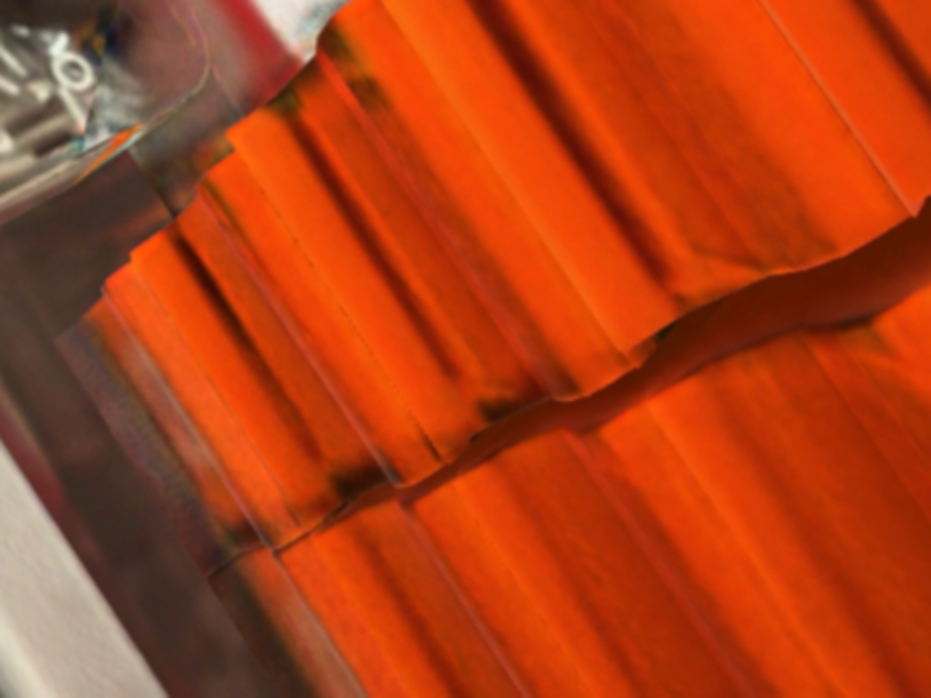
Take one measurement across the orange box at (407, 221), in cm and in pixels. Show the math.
Real size ≈ 7.2 cm
Edges: (283, 87), (573, 400)
Apparent size = √((573 − 283)² + (400 − 87)²) = 427 px
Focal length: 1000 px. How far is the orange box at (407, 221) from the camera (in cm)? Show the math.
Distance from the camera = focal length × real size ÷ apparent size = 1000 × 7.2 ÷ 427 = 16.9 cm
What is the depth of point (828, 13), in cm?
11.7
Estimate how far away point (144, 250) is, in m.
0.209
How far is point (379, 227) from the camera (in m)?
0.173
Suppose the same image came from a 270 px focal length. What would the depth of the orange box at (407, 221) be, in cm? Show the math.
Distance from the camera = focal length × real size ÷ apparent size = 270 × 7.2 ÷ 427 = 4.6 cm
